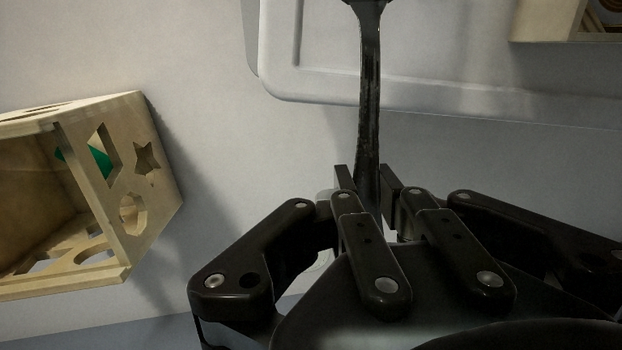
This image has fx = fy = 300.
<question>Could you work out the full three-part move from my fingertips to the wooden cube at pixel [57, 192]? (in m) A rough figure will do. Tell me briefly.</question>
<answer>0.32 meters to the left, 0.08 meters down and 0.17 meters forward to get there.</answer>
